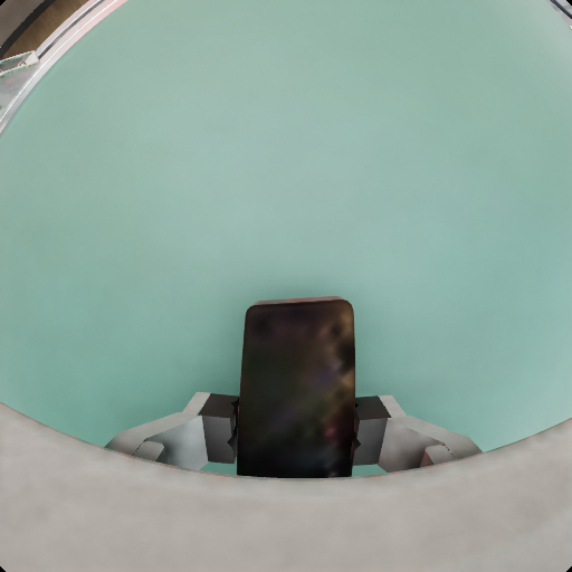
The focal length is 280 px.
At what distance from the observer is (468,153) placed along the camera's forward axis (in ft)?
0.344

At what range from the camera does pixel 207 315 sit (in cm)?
11.3

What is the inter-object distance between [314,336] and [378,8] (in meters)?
0.182

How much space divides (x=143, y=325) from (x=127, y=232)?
0.043m

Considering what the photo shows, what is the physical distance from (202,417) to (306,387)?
0.031m

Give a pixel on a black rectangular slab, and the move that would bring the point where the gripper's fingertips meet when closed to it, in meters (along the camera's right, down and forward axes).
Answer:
(307,409), offset (0.003, -0.009, -0.015)

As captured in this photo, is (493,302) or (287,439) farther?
(493,302)

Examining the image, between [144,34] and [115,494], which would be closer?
[115,494]

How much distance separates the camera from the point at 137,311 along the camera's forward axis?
0.113 m

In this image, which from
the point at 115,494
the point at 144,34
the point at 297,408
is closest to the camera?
the point at 115,494

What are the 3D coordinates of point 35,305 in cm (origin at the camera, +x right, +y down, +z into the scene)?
(-14.6, 1.1, 11.3)

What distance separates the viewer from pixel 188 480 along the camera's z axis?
3.4 centimetres

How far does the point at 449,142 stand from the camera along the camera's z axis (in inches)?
4.11

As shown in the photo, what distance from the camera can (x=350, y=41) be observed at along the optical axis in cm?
9.9

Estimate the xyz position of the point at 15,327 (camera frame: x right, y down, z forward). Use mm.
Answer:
(-175, 27, 115)

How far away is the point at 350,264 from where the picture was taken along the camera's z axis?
4.36 inches

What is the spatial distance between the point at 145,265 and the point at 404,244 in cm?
11.3

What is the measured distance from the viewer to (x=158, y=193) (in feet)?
0.353
